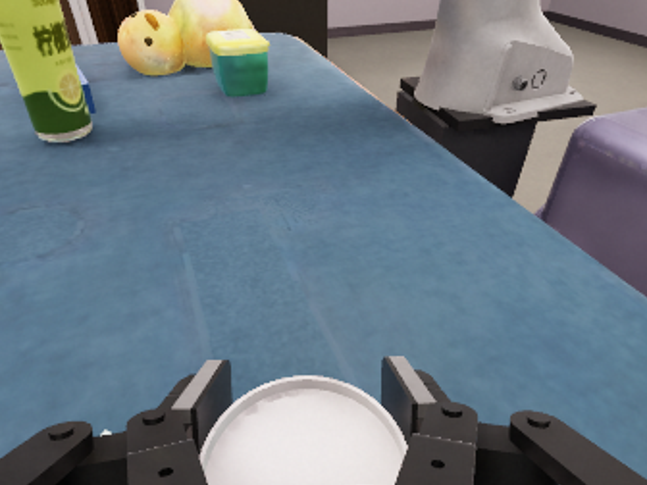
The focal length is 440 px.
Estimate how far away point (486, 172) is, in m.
0.615
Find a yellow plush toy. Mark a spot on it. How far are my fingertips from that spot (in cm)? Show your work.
Where the fingertips would meet: pixel (306, 390), depth ≈ 14.9 cm
Yellow plush toy: pixel (153, 52), depth ≈ 65.4 cm
Forward = object depth - fingertip depth = 65.4 - 14.9 = 50.5 cm
Right of the fingertips ≈ -25.0 cm
Down from the fingertips ≈ -35.9 cm
Total distance = √(forward² + right² + down²) = √(50.5² + (-25.0)² + (-35.9)²) = 66.8 cm
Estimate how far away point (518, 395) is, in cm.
25.2
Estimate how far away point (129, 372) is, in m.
0.261
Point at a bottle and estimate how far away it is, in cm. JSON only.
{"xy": [8, 4], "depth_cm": 40.1}
